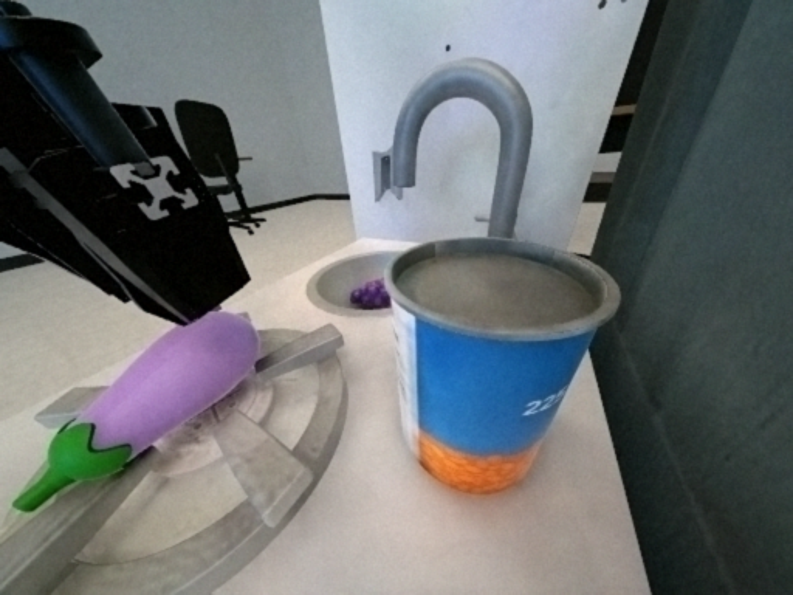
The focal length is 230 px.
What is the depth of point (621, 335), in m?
0.235
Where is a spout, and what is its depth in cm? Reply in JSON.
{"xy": [443, 76], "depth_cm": 14.6}
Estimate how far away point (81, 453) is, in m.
0.070
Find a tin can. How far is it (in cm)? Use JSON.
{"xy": [465, 315], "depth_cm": 6.4}
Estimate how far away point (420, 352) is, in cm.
6.4
